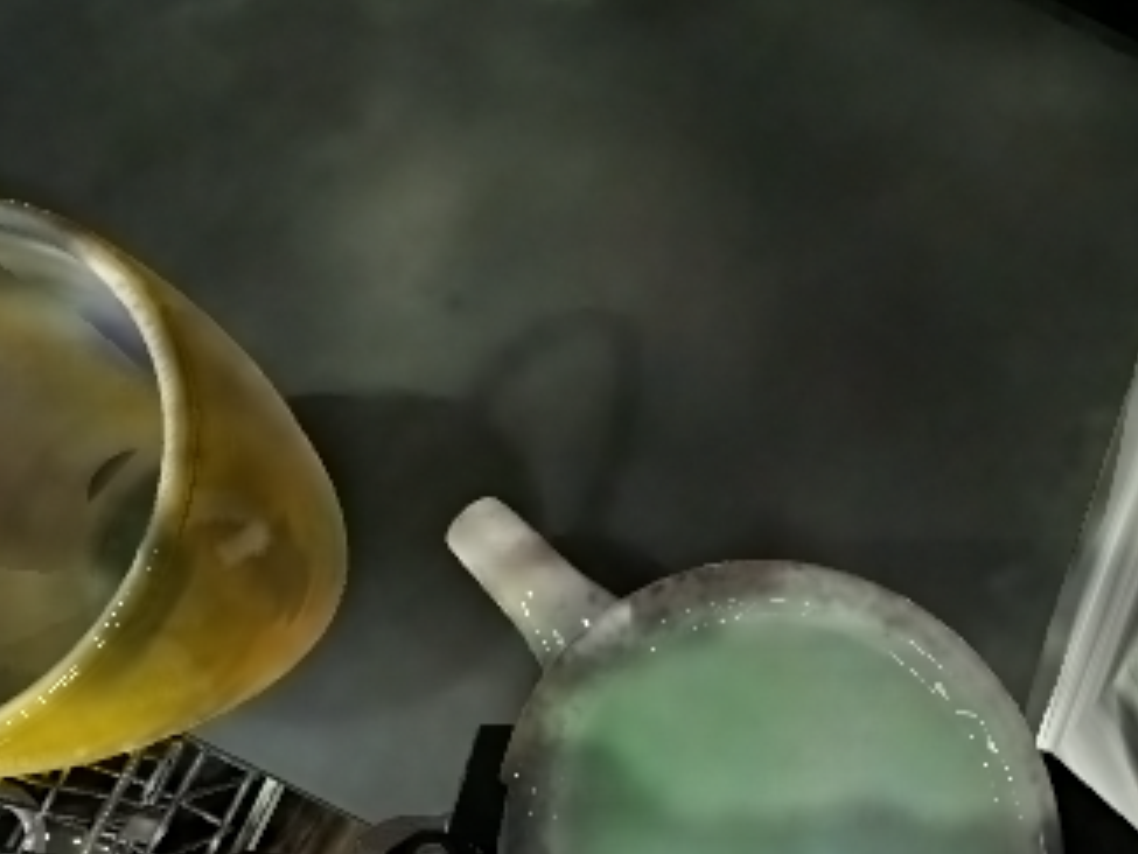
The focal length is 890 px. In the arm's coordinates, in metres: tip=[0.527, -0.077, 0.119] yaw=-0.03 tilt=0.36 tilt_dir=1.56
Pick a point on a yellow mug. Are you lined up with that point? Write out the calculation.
Yellow mug: at (50, 575)
Going straight down, the gripper lands at: (699, 735)
Offset right in the image ≈ -0.156 m
Offset up in the image ≈ 0.031 m
Image right, in the arm's axes = (cos(yaw), sin(yaw)) = (cos(-0.03), sin(-0.03)) = (1.000, -0.030)
Image up, in the arm's axes = (-sin(yaw), cos(yaw)) = (0.030, 1.000)
Move = offset right × image right + offset up × image up = -0.156 × (1.000, -0.030) + 0.031 × (0.030, 1.000) = (-0.155, 0.036) m
Target = tip + move = (0.527, -0.077) + (-0.155, 0.036) = (0.372, -0.041) m
Distance to move = √((-0.155)² + 0.036²) = 0.159 m
Lined up (within 0.02 m)? 0.159 ≥ 0.02, so no
